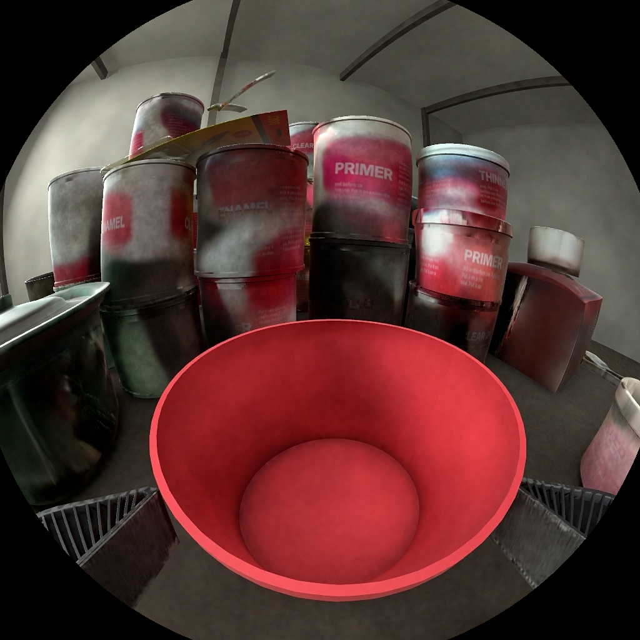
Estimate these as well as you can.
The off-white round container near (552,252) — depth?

16.5 cm

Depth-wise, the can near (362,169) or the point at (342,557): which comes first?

The point at (342,557)

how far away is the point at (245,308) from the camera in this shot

18.7 cm

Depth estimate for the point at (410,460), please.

11.0 cm

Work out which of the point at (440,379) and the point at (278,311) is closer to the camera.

The point at (440,379)

